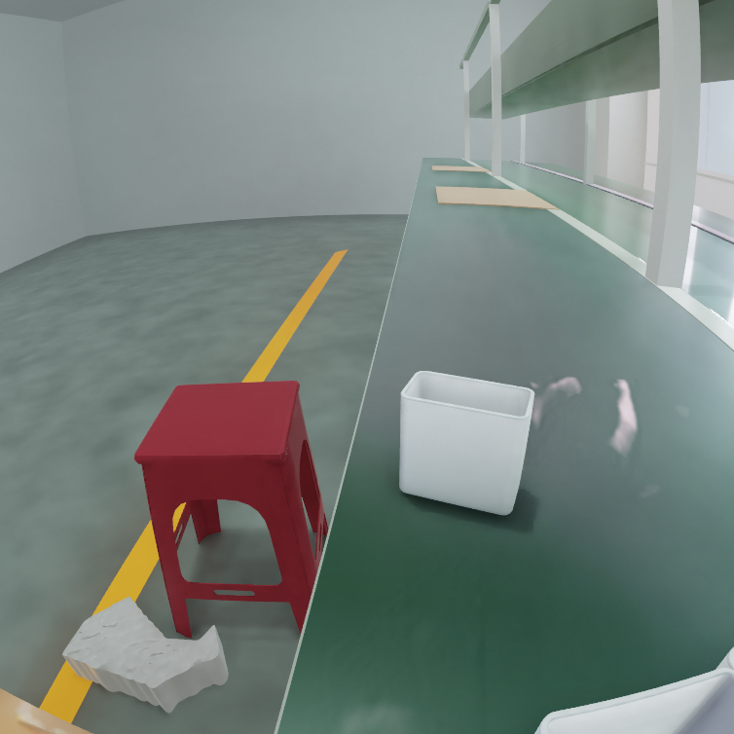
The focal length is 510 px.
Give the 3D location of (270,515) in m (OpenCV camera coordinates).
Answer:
(-0.167, 0.256, 0.850)

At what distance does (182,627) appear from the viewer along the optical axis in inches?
37.72

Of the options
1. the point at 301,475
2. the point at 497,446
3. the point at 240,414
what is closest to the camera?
the point at 497,446

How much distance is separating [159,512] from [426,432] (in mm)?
771

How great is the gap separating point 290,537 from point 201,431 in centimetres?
24.8

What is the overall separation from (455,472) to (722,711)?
15.9cm

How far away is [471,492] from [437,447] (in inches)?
1.12

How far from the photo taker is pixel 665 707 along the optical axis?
9.8cm

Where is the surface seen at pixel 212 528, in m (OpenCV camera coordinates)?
(-0.408, 0.424, 1.271)

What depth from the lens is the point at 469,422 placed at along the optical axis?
0.729 feet

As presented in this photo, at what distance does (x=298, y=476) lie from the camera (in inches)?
35.66

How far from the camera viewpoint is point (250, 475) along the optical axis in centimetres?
82.2

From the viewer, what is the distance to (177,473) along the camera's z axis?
0.819 m

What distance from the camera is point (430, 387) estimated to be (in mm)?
256

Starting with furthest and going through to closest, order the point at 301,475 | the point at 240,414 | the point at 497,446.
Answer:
1. the point at 301,475
2. the point at 240,414
3. the point at 497,446

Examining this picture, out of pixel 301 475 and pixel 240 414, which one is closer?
pixel 240 414

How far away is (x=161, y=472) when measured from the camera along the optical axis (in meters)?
0.818

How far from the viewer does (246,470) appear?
0.819 metres

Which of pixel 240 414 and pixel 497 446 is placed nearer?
pixel 497 446

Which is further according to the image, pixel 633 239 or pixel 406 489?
pixel 633 239

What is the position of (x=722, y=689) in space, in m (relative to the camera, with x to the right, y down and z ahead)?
(0.097, 0.083, 0.095)

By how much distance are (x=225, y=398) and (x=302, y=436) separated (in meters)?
0.170

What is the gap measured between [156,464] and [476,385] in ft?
2.356
